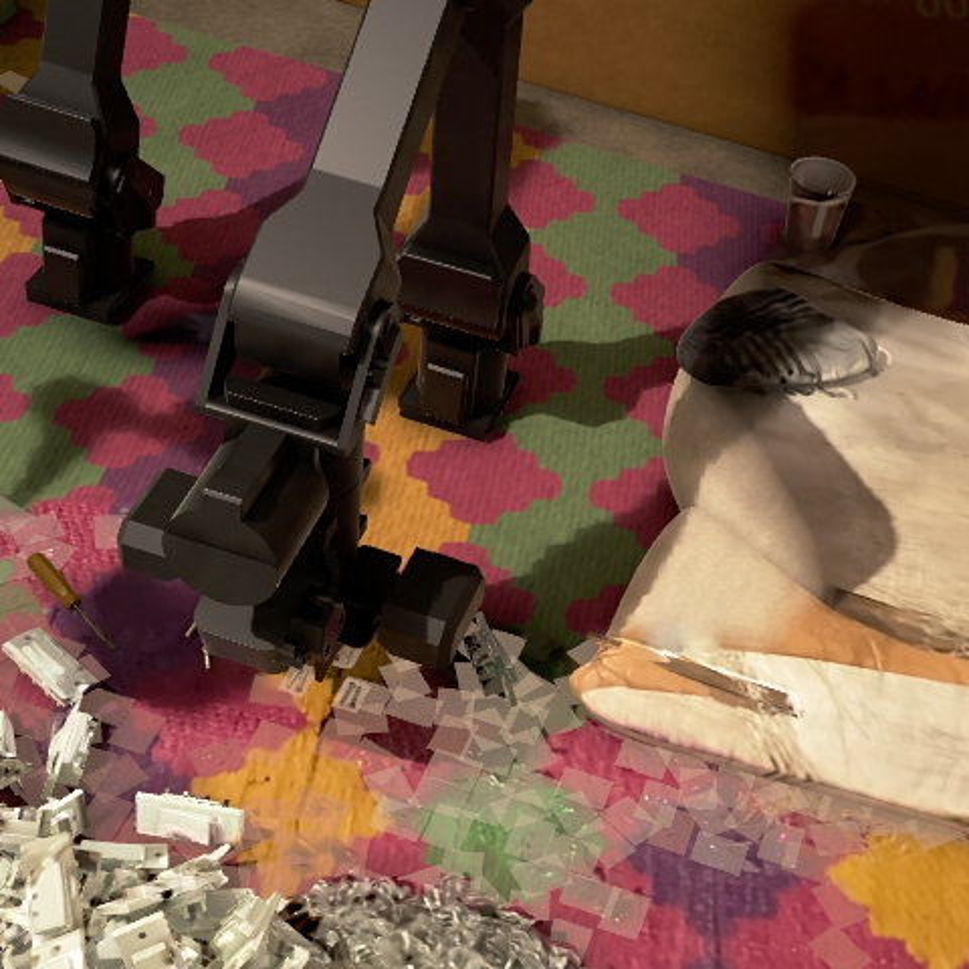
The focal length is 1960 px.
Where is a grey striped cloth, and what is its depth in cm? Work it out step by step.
Location: (770, 324)
Endpoints: (680, 340), (861, 331)
Apparent span = sqrt((861 - 680)^2 + (340 - 331)^2) = 181 px
True span ≈ 12.5 cm
Depth = focal length * true span / apparent span = 1960 * 12.5 / 181 = 135.4 cm
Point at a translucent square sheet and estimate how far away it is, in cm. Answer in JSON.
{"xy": [521, 838], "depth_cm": 104.0}
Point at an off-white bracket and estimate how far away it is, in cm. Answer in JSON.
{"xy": [251, 911], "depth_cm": 90.8}
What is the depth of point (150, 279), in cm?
134.8
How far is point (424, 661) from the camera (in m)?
1.01
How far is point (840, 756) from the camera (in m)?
1.08
